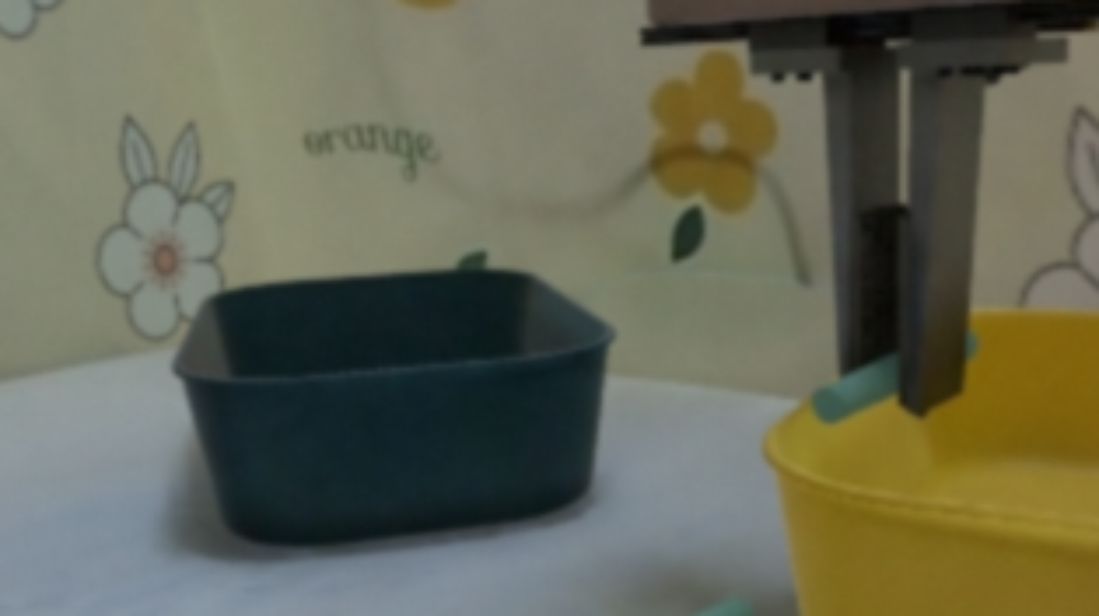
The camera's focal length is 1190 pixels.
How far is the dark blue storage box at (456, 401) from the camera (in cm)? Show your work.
Physical span ≈ 14.3 cm
Edge pixels: (193, 422), (601, 391)
Apparent span = √((601 - 193)² + (422 - 391)²) = 409 px
Distance from the camera = focal length · physical span / apparent span = 1190 · 14.3 / 409 = 41.6 cm
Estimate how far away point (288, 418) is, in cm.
39.8
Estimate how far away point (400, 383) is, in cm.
40.4
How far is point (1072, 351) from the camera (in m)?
0.465
